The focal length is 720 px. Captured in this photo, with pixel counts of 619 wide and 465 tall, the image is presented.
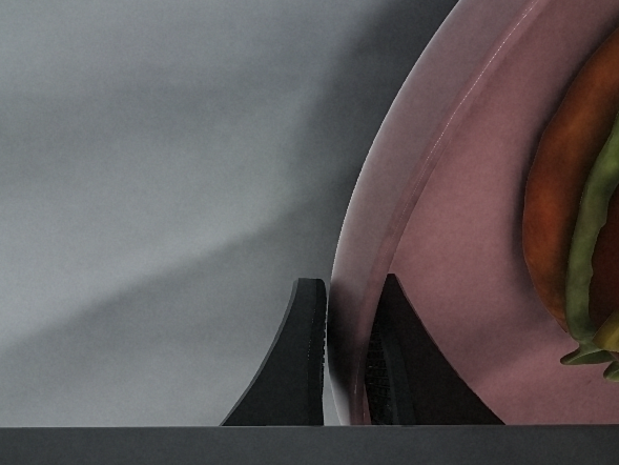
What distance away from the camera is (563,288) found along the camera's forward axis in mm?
173

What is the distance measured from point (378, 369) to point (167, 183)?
68 millimetres

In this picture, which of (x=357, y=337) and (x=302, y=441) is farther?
(x=357, y=337)

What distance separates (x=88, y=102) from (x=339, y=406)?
83 millimetres

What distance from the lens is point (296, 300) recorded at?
0.141 m

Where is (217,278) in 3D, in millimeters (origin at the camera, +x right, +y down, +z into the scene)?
(-25, 12, 191)

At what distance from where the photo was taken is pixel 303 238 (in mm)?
197

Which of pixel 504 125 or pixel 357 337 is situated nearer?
pixel 357 337

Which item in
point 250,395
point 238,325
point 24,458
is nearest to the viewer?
point 24,458

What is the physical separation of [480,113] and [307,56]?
0.140ft

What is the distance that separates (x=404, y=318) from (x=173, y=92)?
0.234ft

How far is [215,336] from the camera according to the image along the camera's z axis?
0.662 feet

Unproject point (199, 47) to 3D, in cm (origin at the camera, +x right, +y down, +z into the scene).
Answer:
(-2.4, -4.0, 15.6)

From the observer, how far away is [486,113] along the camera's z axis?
15.9 cm

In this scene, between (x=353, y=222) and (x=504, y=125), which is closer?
(x=353, y=222)

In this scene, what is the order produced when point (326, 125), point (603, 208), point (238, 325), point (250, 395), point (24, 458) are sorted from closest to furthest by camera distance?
point (24, 458)
point (250, 395)
point (603, 208)
point (326, 125)
point (238, 325)

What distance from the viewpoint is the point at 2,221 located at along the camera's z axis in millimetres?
157

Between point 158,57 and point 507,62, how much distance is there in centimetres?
7.4

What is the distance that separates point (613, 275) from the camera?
15.1 cm

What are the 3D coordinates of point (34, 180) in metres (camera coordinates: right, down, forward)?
(-0.059, -0.011, 0.155)

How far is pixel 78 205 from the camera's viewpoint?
0.534 feet

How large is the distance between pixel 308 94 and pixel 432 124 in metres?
0.063

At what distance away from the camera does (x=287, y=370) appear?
120 mm
